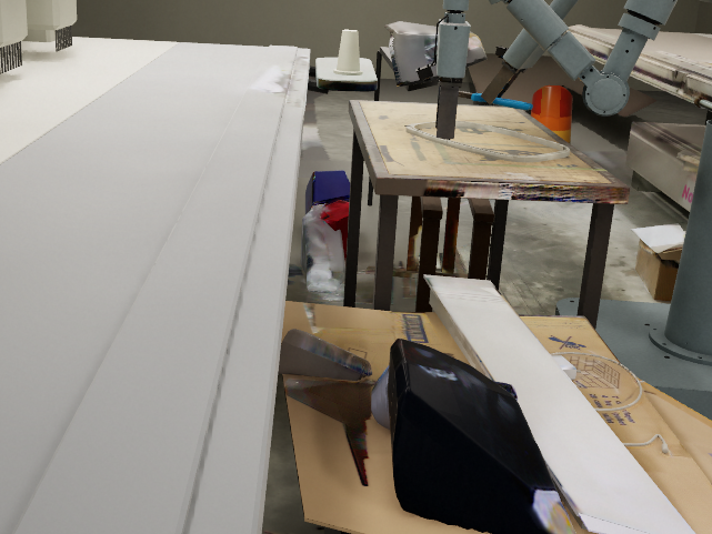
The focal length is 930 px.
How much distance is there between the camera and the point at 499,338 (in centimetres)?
147.5

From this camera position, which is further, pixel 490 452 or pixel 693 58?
pixel 693 58

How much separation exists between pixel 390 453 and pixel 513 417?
0.163m

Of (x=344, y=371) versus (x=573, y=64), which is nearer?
(x=344, y=371)

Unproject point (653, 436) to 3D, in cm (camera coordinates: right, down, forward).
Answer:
(40.3, 23.0, 126.5)

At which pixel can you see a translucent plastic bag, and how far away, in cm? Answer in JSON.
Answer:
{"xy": [324, 240], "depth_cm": 343.9}

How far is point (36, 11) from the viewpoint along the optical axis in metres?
2.335

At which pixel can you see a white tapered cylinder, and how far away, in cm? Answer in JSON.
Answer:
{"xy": [351, 42], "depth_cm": 258.8}

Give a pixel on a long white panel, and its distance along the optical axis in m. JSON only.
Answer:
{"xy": [542, 391], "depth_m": 1.318}

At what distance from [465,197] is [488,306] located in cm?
19.4

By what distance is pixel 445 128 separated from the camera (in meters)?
1.546

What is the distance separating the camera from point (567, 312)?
2275 mm

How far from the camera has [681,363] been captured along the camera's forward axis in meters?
2.024

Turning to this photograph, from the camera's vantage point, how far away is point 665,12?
151.4cm

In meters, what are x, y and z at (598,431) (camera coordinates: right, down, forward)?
(0.319, 0.217, 1.230)

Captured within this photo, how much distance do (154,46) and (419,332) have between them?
164.4cm

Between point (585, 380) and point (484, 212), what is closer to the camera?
point (585, 380)

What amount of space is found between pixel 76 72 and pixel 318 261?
4.505ft

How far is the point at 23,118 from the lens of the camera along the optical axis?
5.341 feet

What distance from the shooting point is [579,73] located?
151.6 cm
